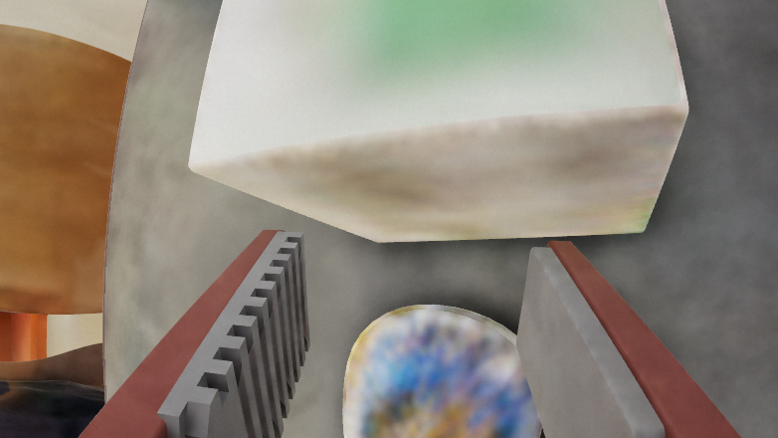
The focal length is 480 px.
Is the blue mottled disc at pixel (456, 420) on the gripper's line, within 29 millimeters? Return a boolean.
False
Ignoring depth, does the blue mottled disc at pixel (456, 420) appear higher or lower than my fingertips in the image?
In the image, the blue mottled disc at pixel (456, 420) appears lower than the fingertips.
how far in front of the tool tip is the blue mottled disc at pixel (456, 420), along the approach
Approx. 23 millimeters.
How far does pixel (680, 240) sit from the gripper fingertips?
The fingertips are 74 millimeters from pixel (680, 240).
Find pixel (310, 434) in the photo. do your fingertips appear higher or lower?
The fingertips are higher in the photo.
